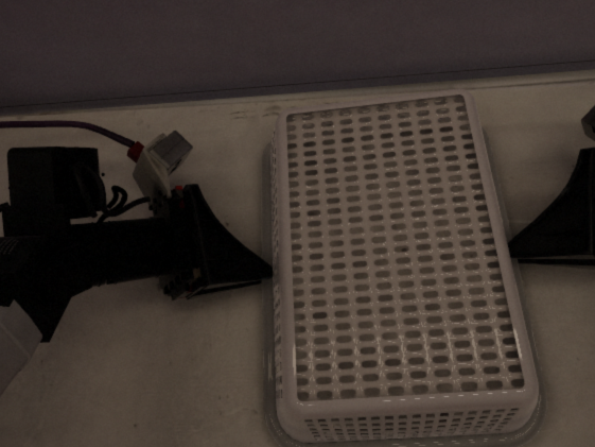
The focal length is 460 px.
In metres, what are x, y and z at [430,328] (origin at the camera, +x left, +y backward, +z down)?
(-0.104, -0.360, 0.082)

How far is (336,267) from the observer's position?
1.656ft

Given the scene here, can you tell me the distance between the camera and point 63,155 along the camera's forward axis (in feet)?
1.218

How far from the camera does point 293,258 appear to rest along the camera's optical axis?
512 mm

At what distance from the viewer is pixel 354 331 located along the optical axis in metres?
0.368

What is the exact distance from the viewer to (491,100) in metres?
0.560

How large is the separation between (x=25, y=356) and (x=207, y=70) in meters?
0.381

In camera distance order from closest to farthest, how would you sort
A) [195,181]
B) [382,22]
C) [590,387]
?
[590,387], [382,22], [195,181]

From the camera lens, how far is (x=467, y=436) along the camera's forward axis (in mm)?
421

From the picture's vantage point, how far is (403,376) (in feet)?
1.151

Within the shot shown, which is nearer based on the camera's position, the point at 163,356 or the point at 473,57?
the point at 163,356

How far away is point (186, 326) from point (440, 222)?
30.1 centimetres

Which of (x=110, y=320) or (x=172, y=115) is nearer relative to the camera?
(x=110, y=320)

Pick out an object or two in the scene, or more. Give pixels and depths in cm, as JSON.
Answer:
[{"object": "white plastic basket", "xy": [433, 445], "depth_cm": 42.3}]

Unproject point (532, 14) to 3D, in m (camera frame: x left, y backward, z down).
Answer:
(-0.259, -0.493, -0.229)

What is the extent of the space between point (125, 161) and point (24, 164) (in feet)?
0.712

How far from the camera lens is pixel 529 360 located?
0.340 meters

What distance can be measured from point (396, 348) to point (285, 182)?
206mm
